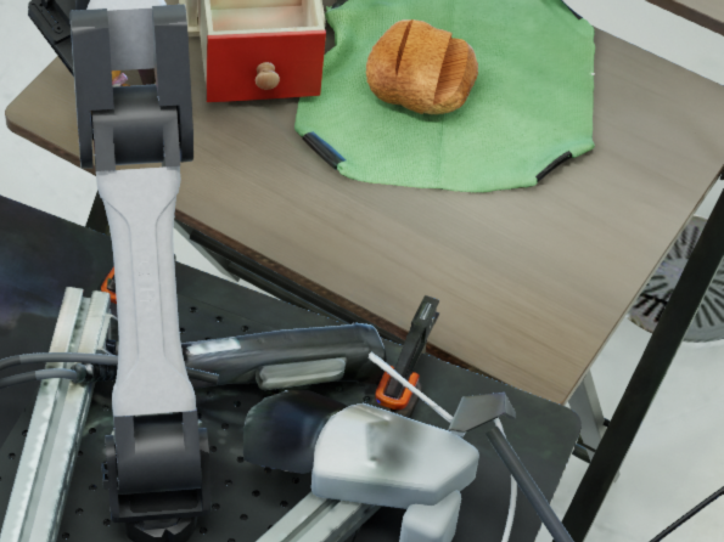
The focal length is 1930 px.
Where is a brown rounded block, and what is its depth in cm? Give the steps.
Location: (403, 68)
Edge pixels: (371, 50), (473, 85)
Span in pixels = √((473 - 371)² + (85 - 50)²) = 108 px
Actual span ≈ 10.7 cm
Depth = focal length · actual span / span in pixels = 1930 · 10.7 / 108 = 191.2 cm
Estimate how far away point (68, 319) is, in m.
1.670
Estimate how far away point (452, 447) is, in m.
1.554
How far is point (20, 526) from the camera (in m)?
1.551
